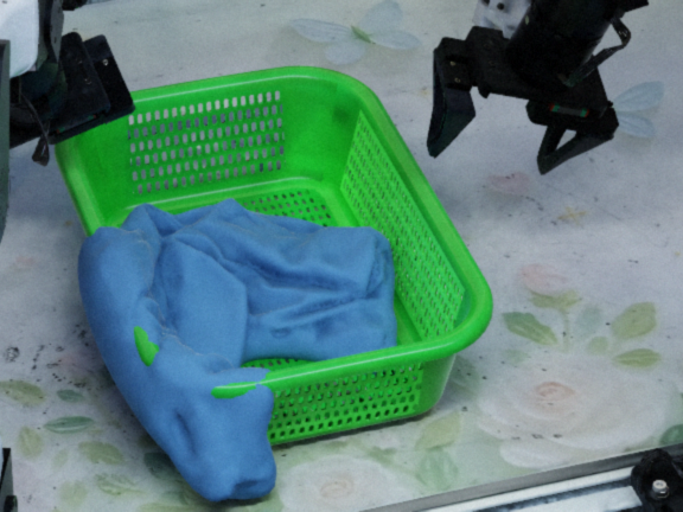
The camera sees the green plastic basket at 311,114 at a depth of 2.30 meters.
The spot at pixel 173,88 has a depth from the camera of 2.26 meters.
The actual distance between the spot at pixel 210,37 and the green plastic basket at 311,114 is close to 0.24 meters.
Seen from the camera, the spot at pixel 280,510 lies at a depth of 2.02 meters.
